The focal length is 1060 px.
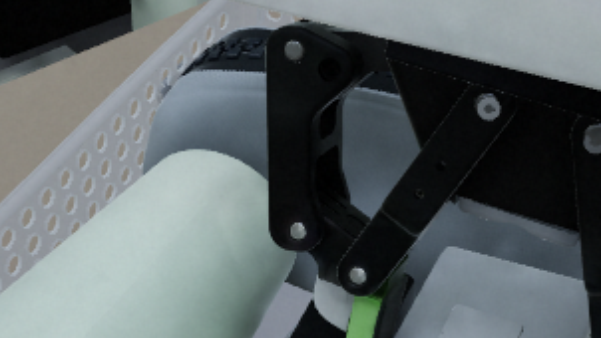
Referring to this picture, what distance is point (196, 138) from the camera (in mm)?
405

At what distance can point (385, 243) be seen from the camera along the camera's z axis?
0.269m

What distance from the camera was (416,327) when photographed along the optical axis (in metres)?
0.303

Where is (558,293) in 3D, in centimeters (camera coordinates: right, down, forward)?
(7.4, 3.6, 31.3)

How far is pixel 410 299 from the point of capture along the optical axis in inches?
14.33

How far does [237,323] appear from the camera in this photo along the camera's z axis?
345 millimetres

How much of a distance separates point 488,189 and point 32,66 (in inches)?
73.20

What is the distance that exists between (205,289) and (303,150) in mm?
82

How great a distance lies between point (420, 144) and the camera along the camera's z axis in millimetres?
264

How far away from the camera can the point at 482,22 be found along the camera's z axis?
148mm

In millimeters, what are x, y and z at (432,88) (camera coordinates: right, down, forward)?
(31, -19, 257)

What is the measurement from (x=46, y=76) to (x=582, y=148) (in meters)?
0.359

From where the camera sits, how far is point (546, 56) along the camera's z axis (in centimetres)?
14.6

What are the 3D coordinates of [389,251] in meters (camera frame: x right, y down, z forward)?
(0.022, 0.021, 0.270)

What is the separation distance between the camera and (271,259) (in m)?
0.371

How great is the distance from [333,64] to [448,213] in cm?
13.7
